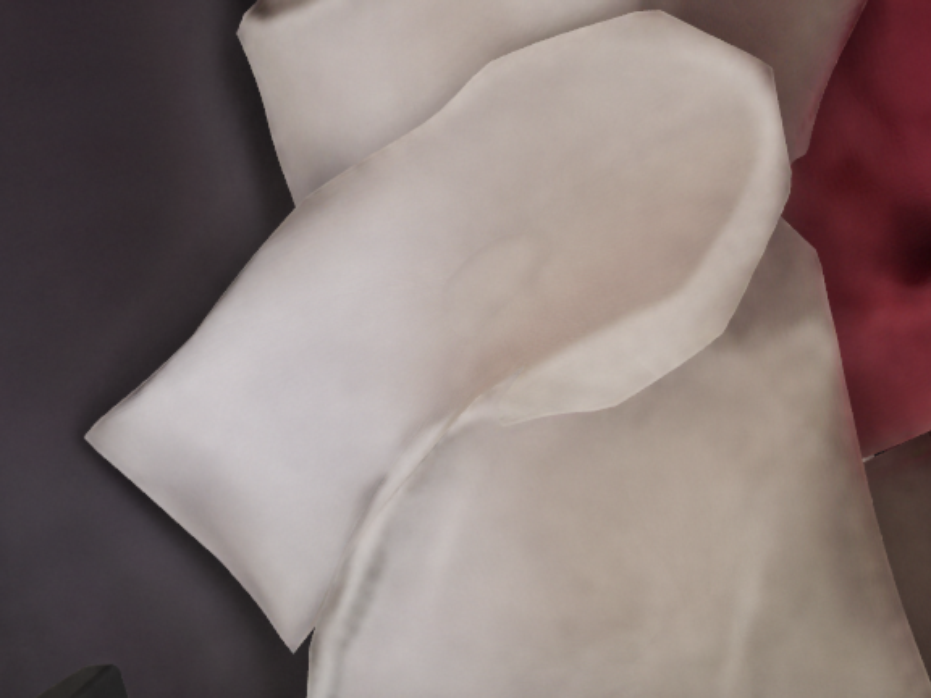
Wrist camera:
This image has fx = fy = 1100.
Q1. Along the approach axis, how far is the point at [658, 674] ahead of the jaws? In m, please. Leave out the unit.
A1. 0.071

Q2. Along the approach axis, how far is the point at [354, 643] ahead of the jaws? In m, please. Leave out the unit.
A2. 0.054

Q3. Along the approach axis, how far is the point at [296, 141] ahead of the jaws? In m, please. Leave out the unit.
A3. 0.085

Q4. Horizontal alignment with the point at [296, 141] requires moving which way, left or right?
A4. left

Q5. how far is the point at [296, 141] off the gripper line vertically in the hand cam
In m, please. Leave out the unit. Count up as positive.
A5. 0.032

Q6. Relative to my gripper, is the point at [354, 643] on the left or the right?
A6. left

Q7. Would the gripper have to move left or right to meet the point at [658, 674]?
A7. right

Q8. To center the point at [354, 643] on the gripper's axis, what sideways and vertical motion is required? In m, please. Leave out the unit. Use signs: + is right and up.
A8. -0.037, -0.041

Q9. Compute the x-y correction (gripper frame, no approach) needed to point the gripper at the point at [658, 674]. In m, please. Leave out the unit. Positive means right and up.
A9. 0.013, -0.065

